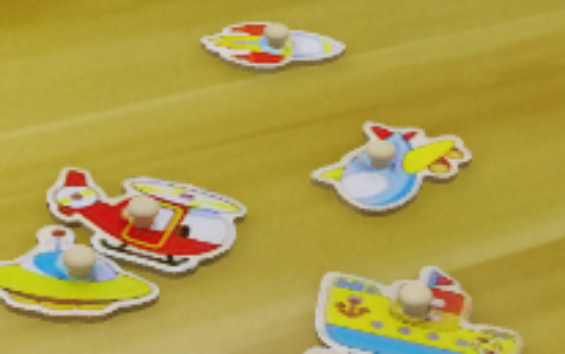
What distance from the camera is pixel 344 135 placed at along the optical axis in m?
0.628

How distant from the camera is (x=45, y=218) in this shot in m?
0.559

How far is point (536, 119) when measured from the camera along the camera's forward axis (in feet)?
2.144

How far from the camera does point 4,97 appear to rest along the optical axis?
63.4cm

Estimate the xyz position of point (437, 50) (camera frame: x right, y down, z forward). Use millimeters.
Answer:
(74, -60, 703)

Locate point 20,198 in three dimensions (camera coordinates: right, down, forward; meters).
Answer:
(-0.100, 0.008, 0.569)

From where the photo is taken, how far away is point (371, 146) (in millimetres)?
598

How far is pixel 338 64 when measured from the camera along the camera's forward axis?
2.241ft

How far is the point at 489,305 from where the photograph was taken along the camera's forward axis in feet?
1.746

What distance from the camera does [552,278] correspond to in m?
0.550

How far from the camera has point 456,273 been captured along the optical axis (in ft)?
1.799
